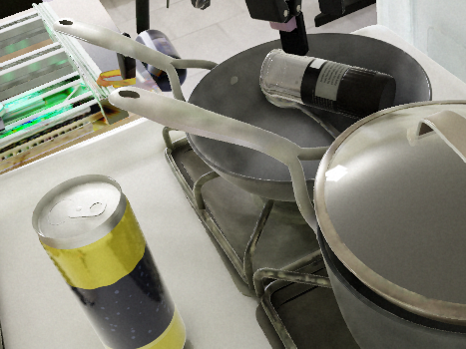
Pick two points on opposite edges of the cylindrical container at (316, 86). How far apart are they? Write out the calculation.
True size ≈ 4.2 cm
Edge pixels: (311, 106), (323, 59)
Size in pixels = √((323 - 311)² + (106 - 59)²) = 49 px
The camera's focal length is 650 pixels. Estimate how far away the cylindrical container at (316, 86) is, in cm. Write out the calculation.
Depth = focal length · true size / size in pixels = 650 · 4.2 / 49 = 55.7 cm
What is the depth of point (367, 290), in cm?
44.0
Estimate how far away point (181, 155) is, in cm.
64.7
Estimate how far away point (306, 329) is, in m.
0.486
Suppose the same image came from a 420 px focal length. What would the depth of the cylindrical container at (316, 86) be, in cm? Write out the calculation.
Depth = focal length · true size / size in pixels = 420 · 4.2 / 49 = 36.0 cm
